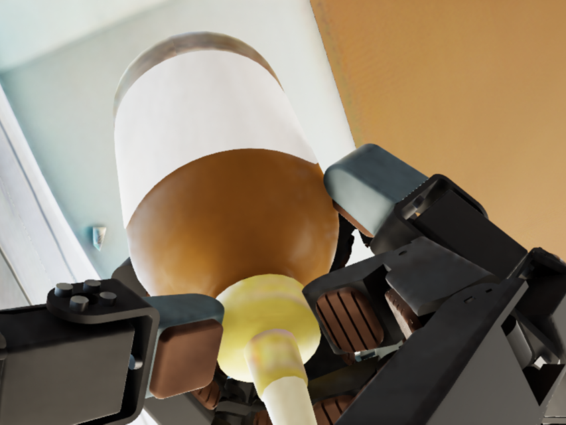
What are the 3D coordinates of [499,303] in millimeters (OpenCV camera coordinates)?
(38, 16, 120)

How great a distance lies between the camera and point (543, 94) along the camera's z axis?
462 millimetres

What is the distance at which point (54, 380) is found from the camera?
14.8 cm

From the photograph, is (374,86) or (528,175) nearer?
(374,86)

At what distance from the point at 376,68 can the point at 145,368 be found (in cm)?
30.3

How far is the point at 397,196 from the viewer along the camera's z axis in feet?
0.661

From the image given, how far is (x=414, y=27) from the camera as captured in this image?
418 mm

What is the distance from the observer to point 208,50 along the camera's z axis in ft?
0.813

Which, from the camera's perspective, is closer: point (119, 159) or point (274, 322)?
point (274, 322)

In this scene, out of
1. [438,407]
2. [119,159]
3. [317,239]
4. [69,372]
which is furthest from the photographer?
[119,159]

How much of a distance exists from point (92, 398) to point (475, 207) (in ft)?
0.407

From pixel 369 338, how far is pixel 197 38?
5.29 inches

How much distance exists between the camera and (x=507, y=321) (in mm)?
128

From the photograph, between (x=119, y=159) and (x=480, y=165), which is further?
(x=480, y=165)

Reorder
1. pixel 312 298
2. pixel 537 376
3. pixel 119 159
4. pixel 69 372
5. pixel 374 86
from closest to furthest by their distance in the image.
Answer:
pixel 537 376 → pixel 69 372 → pixel 312 298 → pixel 119 159 → pixel 374 86

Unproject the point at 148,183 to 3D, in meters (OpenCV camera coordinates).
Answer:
(-0.040, -0.009, 0.206)

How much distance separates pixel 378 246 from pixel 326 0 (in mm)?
235

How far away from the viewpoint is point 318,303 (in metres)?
0.180

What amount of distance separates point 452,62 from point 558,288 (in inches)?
10.63

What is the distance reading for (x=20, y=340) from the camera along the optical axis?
0.468 feet

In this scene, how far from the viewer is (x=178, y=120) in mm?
217

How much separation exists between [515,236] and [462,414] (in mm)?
443

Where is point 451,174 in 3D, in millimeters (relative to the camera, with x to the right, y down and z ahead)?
(117, -27, 479)
